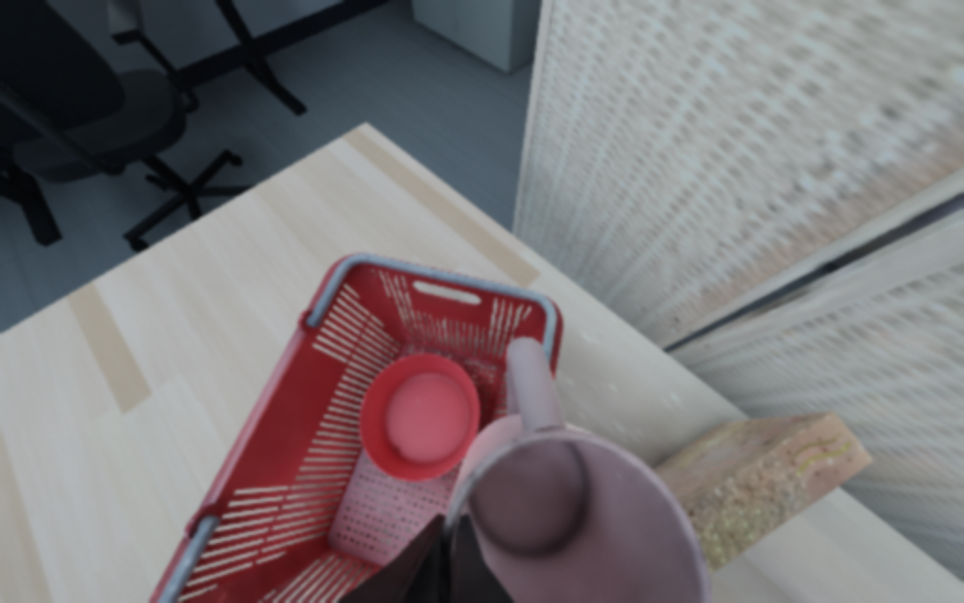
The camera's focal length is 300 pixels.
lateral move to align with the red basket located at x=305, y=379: left 5 inches
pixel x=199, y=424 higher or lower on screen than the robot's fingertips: higher
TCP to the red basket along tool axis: 5 inches
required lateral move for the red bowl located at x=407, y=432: left
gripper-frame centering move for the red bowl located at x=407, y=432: left 3 inches; down 6 inches
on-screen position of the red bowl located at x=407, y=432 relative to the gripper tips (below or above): above
